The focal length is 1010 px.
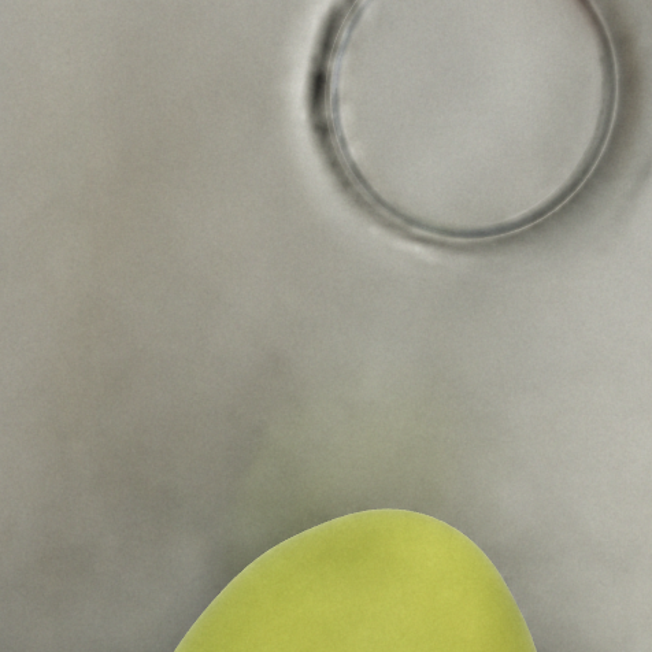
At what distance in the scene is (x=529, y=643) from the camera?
0.282 ft

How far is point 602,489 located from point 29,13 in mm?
97

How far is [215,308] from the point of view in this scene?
5.30 inches

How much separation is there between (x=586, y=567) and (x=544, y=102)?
0.061 m

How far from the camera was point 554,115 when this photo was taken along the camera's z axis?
130mm

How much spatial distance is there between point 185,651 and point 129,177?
0.068 metres

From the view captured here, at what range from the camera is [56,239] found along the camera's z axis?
13.6 cm

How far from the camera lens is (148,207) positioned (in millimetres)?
134

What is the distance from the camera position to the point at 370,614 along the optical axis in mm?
79

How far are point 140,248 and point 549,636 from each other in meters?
0.076

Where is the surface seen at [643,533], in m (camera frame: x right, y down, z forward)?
(0.043, 0.028, 0.133)

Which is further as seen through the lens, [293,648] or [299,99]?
[299,99]

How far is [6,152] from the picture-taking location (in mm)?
135

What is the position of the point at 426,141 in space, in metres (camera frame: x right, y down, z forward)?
(0.013, -0.023, 0.131)

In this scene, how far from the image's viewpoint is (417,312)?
0.133 meters

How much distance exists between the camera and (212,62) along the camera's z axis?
133 mm

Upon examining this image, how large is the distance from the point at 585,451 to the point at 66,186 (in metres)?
0.077

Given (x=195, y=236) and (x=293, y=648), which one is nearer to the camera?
(x=293, y=648)

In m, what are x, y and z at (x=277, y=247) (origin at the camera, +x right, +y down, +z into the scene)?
(-0.006, -0.010, 0.133)
